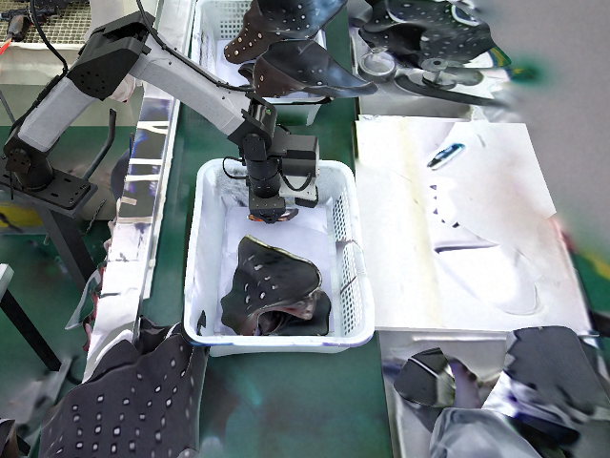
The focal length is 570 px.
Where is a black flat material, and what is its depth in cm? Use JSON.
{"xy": [435, 373], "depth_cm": 96.9}
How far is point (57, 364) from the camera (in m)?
1.63
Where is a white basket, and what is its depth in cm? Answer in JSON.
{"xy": [345, 221], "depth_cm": 109.5}
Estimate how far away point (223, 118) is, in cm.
88.4
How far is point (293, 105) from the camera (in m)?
1.26
